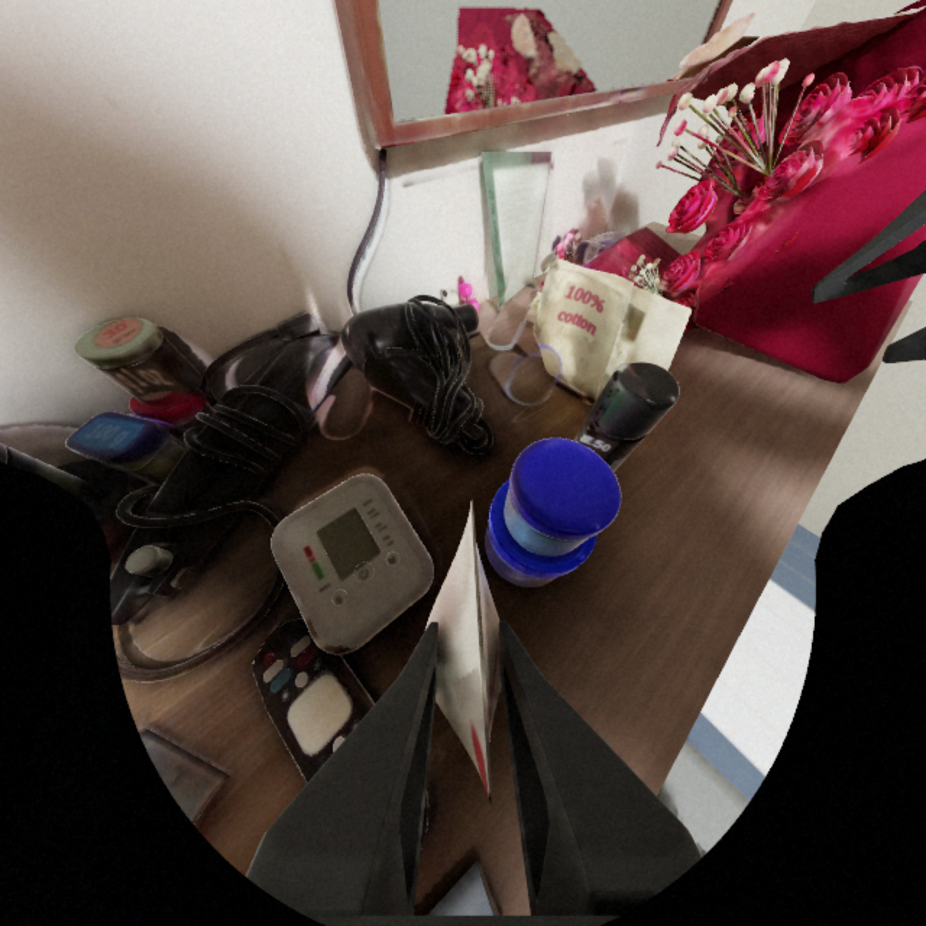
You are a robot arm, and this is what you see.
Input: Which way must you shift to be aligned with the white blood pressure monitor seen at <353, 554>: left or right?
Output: Left for the white blood pressure monitor seen at <353, 554>.
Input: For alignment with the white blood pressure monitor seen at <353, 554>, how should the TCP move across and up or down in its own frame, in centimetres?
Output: The sideways and vertical offset from the gripper's axis to the white blood pressure monitor seen at <353, 554> is 8.5 centimetres to the left and 2.6 centimetres down.
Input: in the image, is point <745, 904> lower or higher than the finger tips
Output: In the image, point <745, 904> appears lower than the finger tips.
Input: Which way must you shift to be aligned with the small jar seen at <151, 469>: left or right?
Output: Left for the small jar seen at <151, 469>.
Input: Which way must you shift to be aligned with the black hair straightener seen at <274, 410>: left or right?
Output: Left for the black hair straightener seen at <274, 410>.
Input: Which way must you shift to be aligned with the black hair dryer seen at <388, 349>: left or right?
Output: Left for the black hair dryer seen at <388, 349>.
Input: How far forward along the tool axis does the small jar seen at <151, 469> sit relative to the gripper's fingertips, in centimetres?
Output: It's 13.0 centimetres.
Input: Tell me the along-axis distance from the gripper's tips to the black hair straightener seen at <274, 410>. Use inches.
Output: 7.8 inches along the approach axis.
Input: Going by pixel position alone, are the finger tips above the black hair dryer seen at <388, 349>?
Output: No.
